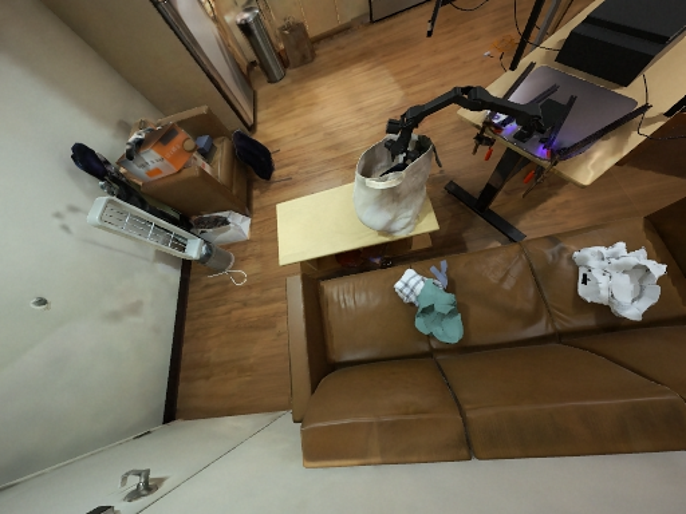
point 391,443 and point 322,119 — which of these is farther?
point 322,119

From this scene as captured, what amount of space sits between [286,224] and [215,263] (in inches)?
33.61

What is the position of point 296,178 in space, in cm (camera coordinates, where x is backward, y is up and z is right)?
(-233.5, 80.4, -47.4)

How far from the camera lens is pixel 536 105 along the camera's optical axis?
943 mm

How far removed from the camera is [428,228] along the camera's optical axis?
1.382m

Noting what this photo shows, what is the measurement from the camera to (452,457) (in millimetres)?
726

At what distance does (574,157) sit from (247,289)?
227.5 cm

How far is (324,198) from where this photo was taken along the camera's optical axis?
1631 mm

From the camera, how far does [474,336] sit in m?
1.157

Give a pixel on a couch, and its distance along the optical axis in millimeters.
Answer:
(402, 387), 913 millimeters

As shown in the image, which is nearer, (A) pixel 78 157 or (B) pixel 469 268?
(B) pixel 469 268

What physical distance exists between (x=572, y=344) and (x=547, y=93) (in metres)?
1.175

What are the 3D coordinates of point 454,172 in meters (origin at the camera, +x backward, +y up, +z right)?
(-1.942, 0.726, 0.955)

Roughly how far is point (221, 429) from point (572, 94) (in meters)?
2.641

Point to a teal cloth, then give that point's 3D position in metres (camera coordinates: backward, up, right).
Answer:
(441, 308), at (-1.096, -0.248, 0.474)

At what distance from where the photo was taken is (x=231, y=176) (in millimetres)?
2096

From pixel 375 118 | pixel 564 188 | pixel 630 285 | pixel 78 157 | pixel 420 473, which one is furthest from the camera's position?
pixel 375 118

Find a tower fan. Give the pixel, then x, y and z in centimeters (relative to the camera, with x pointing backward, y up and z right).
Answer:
[198, 246], at (-186.3, 8.2, -117.9)

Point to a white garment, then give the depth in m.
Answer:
(630, 293), 0.997 m

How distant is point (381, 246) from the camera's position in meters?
1.662

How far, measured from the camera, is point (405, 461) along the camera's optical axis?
74.9 cm
